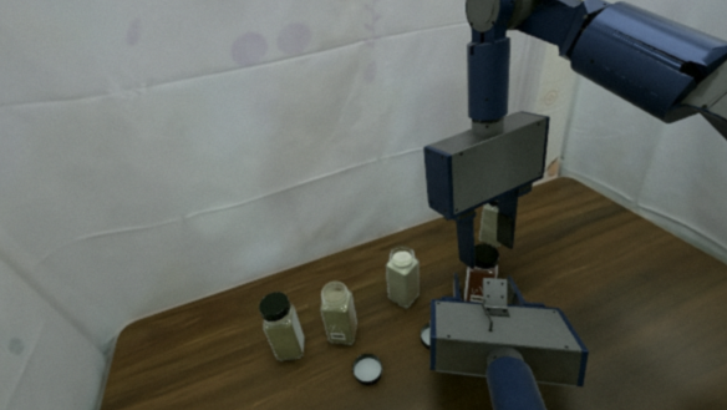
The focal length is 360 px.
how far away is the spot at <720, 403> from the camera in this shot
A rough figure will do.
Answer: approximately 43 centimetres
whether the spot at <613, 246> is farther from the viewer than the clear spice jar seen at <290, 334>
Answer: yes
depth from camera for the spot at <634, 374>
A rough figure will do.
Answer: approximately 47 centimetres
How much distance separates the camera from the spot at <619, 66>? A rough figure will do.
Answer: approximately 28 centimetres
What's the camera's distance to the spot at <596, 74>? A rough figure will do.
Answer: approximately 30 centimetres
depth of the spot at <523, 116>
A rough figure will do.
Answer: approximately 45 centimetres
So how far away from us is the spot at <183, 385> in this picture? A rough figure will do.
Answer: approximately 51 centimetres
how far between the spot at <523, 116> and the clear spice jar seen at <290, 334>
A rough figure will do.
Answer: approximately 42 centimetres
